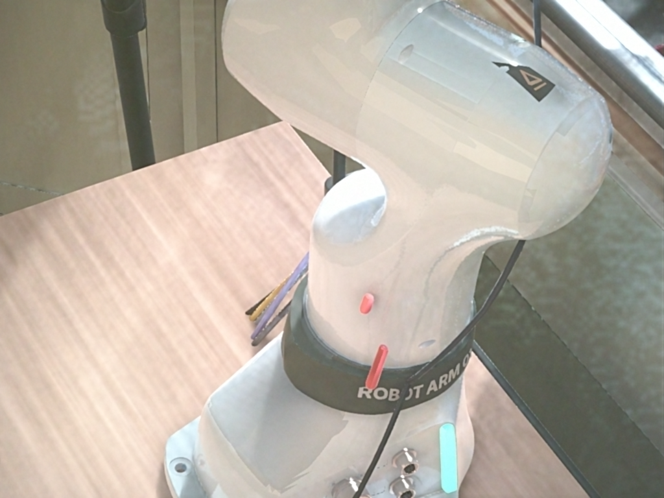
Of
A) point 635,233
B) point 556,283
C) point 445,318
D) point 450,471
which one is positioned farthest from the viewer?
point 556,283

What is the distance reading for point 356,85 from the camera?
3.436ft

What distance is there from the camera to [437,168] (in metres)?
1.032

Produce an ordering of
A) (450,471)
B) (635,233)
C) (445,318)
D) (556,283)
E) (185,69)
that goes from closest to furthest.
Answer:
1. (445,318)
2. (450,471)
3. (635,233)
4. (556,283)
5. (185,69)

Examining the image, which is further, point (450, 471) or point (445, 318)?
point (450, 471)

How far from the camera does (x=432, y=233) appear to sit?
1.074 m

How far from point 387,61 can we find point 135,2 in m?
0.673

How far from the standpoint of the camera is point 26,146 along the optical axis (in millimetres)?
2296

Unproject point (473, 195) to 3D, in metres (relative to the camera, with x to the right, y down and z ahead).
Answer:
(0.079, -0.030, 1.030)

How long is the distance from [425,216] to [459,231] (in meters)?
0.022

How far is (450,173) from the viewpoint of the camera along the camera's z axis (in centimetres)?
102.8

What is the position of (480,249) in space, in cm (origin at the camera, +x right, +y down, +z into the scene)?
(8.9, 0.1, 110.3)

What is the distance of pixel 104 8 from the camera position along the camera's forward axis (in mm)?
1668

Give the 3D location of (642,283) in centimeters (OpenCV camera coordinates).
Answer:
(23.7, 2.6, 140.3)

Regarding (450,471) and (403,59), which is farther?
(450,471)

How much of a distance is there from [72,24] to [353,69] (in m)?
1.142

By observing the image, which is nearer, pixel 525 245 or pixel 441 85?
pixel 441 85

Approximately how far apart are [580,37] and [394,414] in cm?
39.9

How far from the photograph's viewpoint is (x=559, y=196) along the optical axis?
1021 mm

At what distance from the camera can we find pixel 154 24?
82.62 inches

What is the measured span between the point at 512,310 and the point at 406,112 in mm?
602

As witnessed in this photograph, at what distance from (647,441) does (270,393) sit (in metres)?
0.386

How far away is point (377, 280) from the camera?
1132 millimetres
